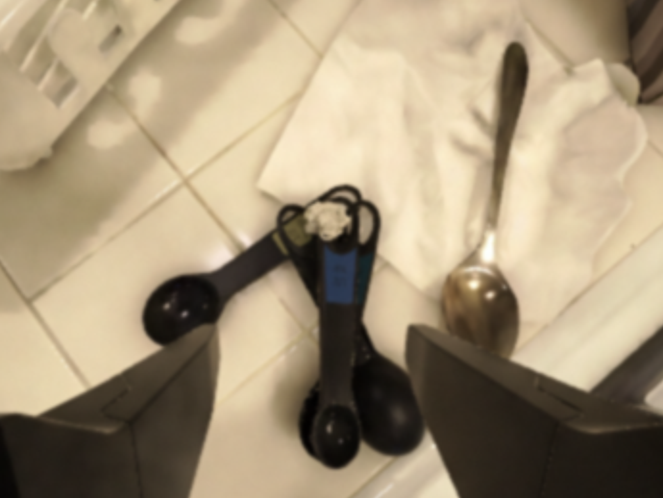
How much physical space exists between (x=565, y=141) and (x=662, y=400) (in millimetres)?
171

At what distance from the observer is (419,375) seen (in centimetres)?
10.0

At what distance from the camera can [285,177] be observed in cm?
23.5

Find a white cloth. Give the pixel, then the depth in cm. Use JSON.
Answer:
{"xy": [408, 68], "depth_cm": 25.8}

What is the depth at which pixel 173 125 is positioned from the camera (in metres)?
0.241

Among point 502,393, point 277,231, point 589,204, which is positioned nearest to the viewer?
point 502,393

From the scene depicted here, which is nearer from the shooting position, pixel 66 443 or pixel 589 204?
pixel 66 443

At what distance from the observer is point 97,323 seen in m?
0.215

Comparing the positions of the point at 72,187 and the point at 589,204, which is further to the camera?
the point at 589,204

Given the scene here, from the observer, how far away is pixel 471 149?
256 mm

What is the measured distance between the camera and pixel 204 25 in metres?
0.255

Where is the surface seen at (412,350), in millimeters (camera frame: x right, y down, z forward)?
(18, 25, 106)

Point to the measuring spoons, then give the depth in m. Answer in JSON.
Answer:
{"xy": [354, 406], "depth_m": 0.209}

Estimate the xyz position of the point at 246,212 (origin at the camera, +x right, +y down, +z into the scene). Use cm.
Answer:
(-5.1, -2.0, 23.7)

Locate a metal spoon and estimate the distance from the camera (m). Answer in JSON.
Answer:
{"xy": [483, 291], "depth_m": 0.242}

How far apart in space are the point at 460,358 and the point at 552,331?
0.197 metres

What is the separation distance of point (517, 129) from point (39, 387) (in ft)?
0.987

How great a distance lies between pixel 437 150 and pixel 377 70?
5.9 centimetres

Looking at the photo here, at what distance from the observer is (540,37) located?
280 mm

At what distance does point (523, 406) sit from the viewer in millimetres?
67
